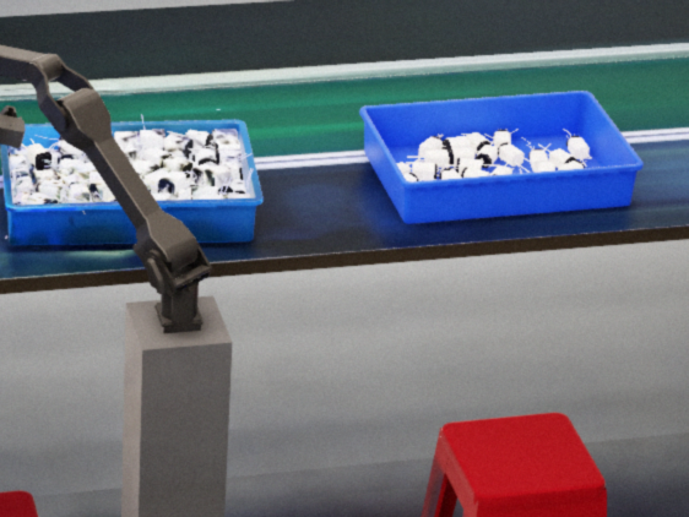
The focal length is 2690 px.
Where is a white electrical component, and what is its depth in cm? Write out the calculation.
Position in the image: (167, 185)
Edge pixels: (159, 191), (185, 174)
Span in pixels = √((185 − 159)² + (191 − 174)²) = 31 px
True span ≈ 5.2 cm
Distance = focal length × true span ÷ span in pixels = 2690 × 5.2 ÷ 31 = 451.2 cm
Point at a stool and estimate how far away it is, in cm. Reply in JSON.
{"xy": [492, 458], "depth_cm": 440.1}
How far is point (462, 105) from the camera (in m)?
4.674
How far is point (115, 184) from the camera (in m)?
4.110
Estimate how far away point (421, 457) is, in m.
5.131
